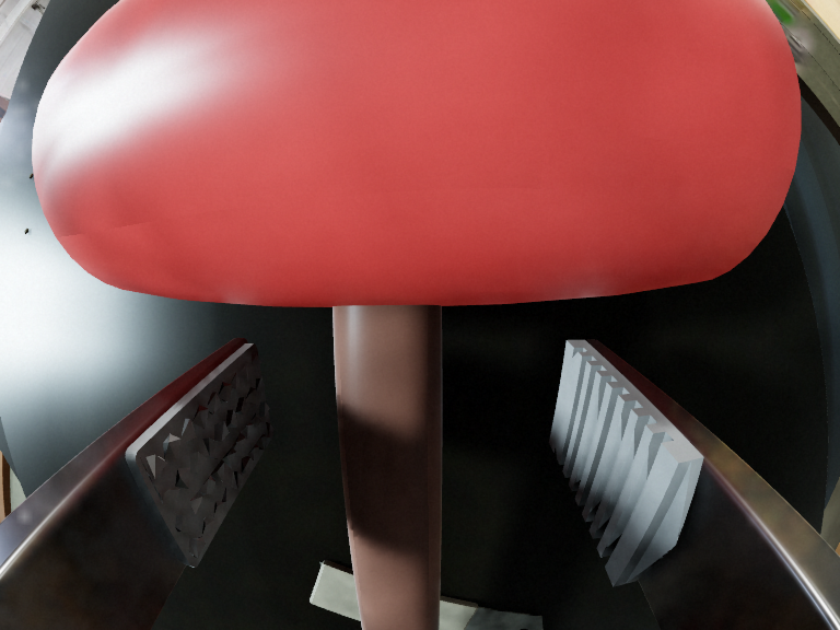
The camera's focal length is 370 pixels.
The separation between the fingertips and pixel <721, 421> measures 10.6 cm.
In the gripper's camera frame, the direction toward pixel <327, 454> is down.
Relative to the jaws and in their own frame, pixel <73, 281> is 13.7 cm left, 2.0 cm up and 3.3 cm forward.
Pixel <327, 454> is positioned to the gripper's left.
